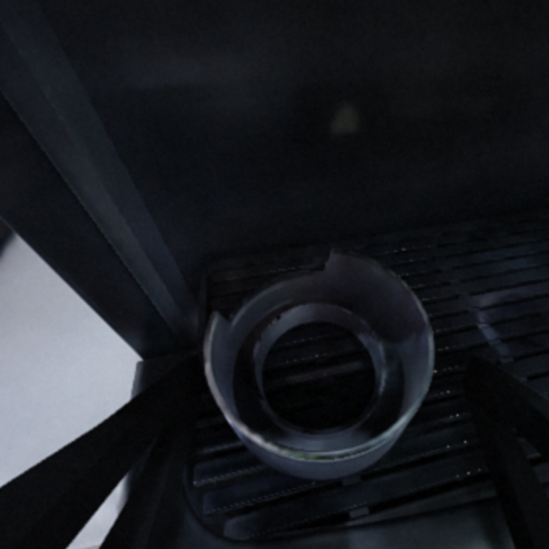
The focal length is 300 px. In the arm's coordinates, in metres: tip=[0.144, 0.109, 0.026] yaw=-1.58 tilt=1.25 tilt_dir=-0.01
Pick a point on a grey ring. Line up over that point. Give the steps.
Grey ring: pixel (380, 310)
Spot straight below the gripper: (331, 392)
Gap right in the picture: about 0.021 m
Gap up in the picture: about 0.029 m
Picture right, in the arm's axes = (cos(yaw), sin(yaw)) = (cos(-1.58), sin(-1.58)) = (-0.009, -1.000)
Picture up, in the arm's axes = (-sin(yaw), cos(yaw)) = (1.000, -0.009)
Move = gap right * picture right + gap up * picture up = 0.021 * (-0.009, -1.000) + 0.029 * (1.000, -0.009) = (0.029, -0.021) m
Target = tip + move = (0.144, 0.109) + (0.029, -0.021) = (0.173, 0.088) m
Length of the move = sqrt(0.029^2 + (-0.021)^2) = 0.036 m
Lined up already (within 0.02 m)? 0.036 >= 0.02, so no
